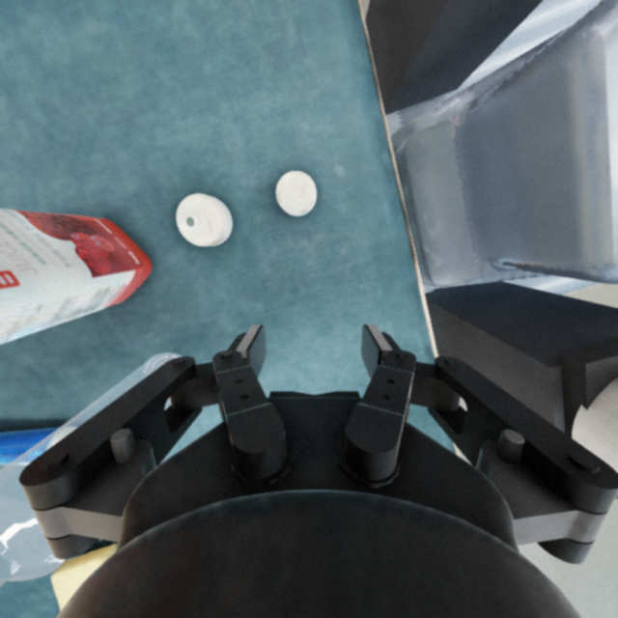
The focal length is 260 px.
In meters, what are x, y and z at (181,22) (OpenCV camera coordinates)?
(-0.092, -0.205, 0.184)

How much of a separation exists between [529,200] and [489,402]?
27.6cm

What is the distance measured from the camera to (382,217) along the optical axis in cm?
21.8

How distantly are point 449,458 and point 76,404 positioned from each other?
356 mm

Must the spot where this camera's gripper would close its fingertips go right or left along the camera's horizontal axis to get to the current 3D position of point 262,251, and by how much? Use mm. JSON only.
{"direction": "left", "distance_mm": 44}

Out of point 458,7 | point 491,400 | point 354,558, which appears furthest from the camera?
point 458,7

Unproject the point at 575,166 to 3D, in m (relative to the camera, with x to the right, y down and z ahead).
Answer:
(0.213, -0.114, 0.205)

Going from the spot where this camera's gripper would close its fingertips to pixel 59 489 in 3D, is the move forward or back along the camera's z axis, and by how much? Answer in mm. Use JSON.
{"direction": "back", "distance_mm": 98}

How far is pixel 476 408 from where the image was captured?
3.30 inches

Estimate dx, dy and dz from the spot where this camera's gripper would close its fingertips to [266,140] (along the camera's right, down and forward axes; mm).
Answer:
(-36, -153, 48)

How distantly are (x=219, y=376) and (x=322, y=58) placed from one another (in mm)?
234

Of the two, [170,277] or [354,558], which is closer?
[354,558]

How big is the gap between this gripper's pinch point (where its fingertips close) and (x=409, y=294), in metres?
0.124

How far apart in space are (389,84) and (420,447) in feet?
1.764

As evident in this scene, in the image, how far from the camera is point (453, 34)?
302 mm

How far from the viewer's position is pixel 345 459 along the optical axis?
6.2cm

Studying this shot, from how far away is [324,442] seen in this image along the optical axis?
68 millimetres

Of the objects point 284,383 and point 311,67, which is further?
point 284,383

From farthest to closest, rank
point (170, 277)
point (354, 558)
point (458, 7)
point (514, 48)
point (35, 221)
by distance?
point (514, 48) → point (458, 7) → point (170, 277) → point (35, 221) → point (354, 558)

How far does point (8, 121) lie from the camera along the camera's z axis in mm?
203

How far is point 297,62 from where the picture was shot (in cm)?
18.9

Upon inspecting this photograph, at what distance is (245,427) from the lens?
62mm

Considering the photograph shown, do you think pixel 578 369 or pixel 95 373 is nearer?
pixel 578 369

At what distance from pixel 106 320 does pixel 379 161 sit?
284 mm

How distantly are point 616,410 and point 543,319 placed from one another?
14.4 cm

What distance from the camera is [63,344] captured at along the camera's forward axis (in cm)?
25.4

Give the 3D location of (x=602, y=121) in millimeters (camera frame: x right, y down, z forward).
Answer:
(209, -134, 183)
